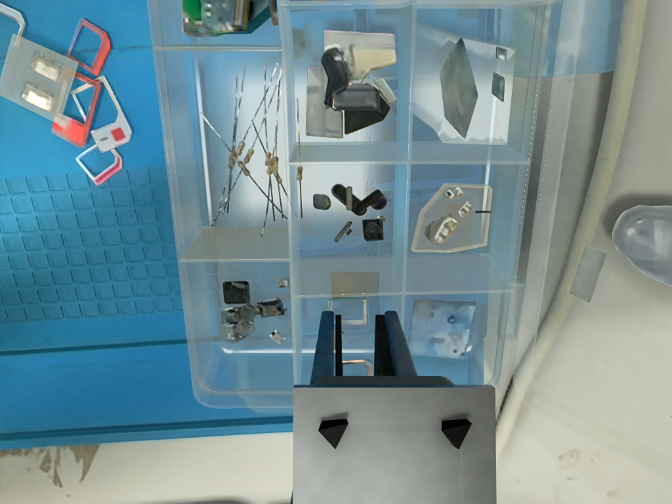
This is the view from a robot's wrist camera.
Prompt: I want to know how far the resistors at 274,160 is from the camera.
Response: approximately 18.6 centimetres

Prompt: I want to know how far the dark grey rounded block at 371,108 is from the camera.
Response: approximately 19.1 centimetres

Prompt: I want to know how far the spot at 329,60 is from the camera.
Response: approximately 18.4 centimetres

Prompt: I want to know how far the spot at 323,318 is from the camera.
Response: approximately 18.1 centimetres

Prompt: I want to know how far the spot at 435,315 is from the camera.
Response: approximately 22.4 centimetres

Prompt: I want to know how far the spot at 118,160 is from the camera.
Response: approximately 21.4 centimetres

